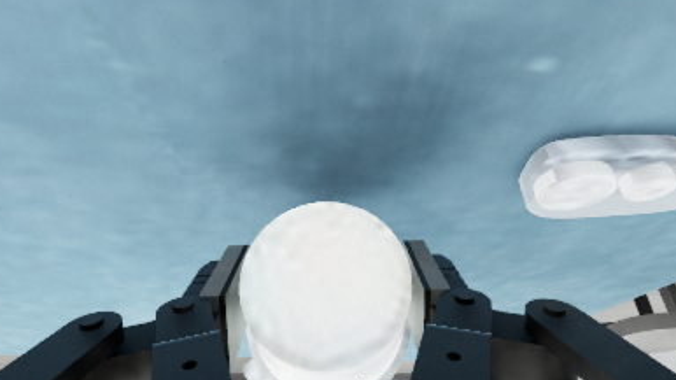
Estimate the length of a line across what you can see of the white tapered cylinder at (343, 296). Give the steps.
Real span ~ 4.6 cm
Opposite edges: (239, 296), (411, 296)
Span in the image = 411 - 239 = 172 px
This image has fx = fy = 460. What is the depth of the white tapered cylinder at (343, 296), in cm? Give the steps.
Distance = focal length * real span / span in the image = 460 * 4.6 / 172 = 12.3 cm
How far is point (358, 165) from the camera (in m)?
0.160
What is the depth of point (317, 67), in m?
0.120
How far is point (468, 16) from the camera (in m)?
0.108
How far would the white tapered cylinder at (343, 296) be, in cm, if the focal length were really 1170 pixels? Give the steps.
Distance = focal length * real span / span in the image = 1170 * 4.6 / 172 = 31.3 cm
